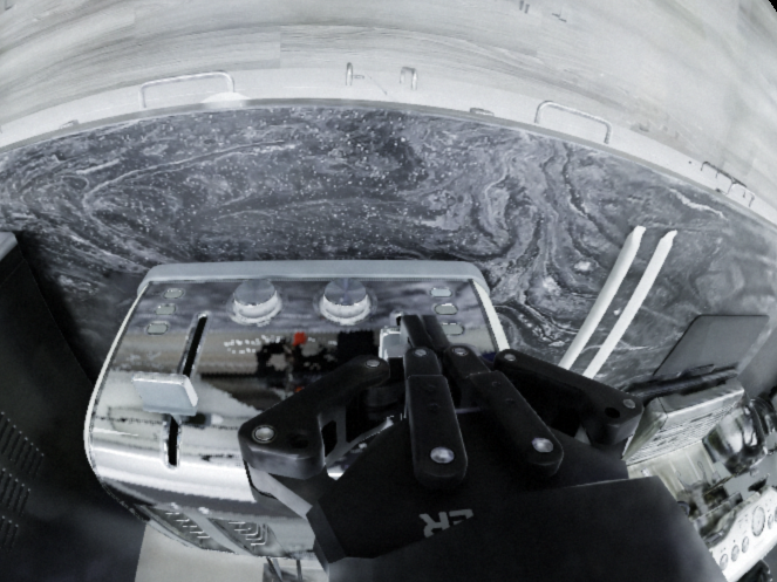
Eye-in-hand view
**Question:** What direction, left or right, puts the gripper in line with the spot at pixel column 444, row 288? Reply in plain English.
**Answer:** Easy: right.

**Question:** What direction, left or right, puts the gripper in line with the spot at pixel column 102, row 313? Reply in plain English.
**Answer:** Easy: left.

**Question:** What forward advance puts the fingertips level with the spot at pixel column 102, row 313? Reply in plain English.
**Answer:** Approx. 4.9 inches.

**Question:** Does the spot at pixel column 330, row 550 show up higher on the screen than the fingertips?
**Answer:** No.

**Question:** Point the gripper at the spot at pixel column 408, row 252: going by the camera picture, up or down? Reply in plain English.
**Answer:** Up from the camera's view.

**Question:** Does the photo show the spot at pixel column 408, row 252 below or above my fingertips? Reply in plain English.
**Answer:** The spot at pixel column 408, row 252 appears above the fingertips in the photo.

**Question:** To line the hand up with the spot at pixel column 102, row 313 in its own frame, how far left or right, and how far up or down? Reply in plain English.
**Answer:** Move 11.2 inches left and 1.6 inches down.

